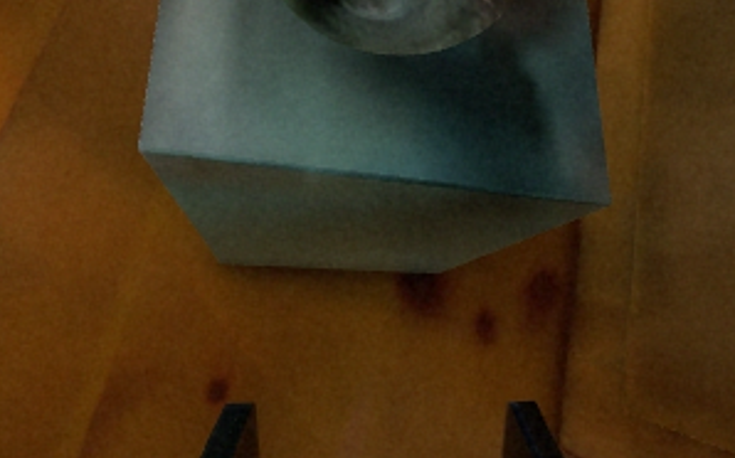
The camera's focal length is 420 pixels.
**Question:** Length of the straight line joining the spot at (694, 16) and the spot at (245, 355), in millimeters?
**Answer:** 281 millimeters

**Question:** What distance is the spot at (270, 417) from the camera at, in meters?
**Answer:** Depth: 0.211 meters.

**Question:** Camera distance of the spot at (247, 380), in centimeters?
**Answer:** Depth: 21.0 centimeters.

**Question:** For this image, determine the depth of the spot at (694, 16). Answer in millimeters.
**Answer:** The spot at (694, 16) sits about 198 millimeters away.

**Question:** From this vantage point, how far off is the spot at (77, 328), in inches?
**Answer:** The camera is 7.7 inches from the spot at (77, 328).

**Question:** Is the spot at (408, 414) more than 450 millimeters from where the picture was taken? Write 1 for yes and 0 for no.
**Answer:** 0

